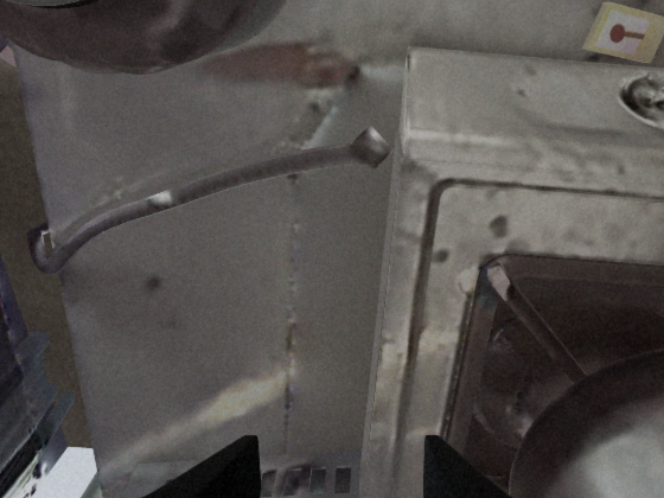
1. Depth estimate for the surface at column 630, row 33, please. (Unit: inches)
Roughly 12.6 in.
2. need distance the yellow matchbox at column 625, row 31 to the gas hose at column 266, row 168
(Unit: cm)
Estimated: 26.4 cm.
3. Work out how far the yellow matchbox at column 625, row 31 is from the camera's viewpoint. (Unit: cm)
That's 32.0 cm.
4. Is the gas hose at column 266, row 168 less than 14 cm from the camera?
No
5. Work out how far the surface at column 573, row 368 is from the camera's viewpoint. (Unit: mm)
Estimated at 255 mm.
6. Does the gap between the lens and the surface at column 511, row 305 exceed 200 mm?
Yes
